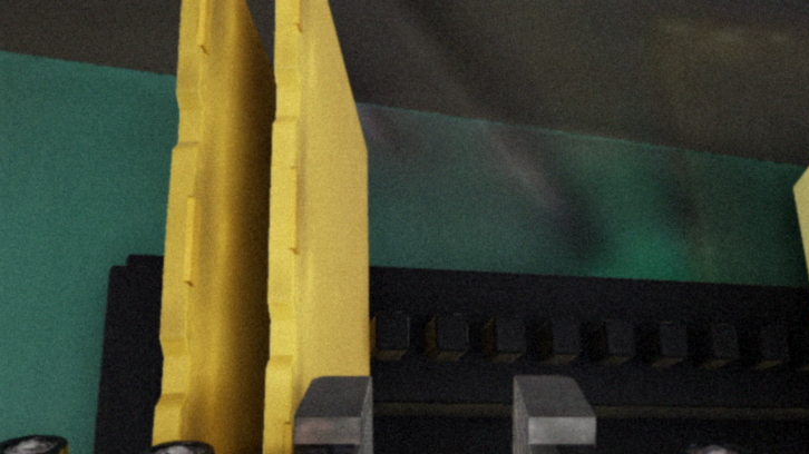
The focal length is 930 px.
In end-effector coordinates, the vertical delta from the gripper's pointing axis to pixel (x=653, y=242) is 0.2 cm up.
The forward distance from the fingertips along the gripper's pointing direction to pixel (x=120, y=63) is 18.8 cm.
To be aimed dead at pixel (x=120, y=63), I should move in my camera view up.
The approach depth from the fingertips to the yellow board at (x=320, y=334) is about 5.4 cm.
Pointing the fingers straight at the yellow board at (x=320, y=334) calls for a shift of 2.2 cm to the left and 0.3 cm up.
